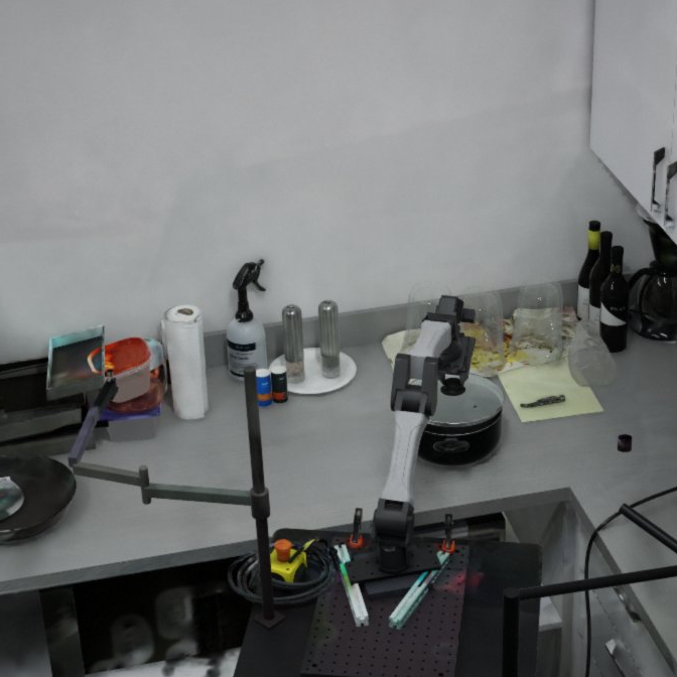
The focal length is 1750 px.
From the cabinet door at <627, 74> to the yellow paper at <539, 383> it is 81 cm.
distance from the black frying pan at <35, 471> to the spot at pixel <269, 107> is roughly 105 cm
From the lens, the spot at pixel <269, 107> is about 430 cm away.
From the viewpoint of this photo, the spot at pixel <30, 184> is 426 cm away.
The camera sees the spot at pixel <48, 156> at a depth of 423 cm.
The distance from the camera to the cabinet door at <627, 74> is 420 cm.
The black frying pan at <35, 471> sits 417 cm from the camera.
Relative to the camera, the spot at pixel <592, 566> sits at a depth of 408 cm.
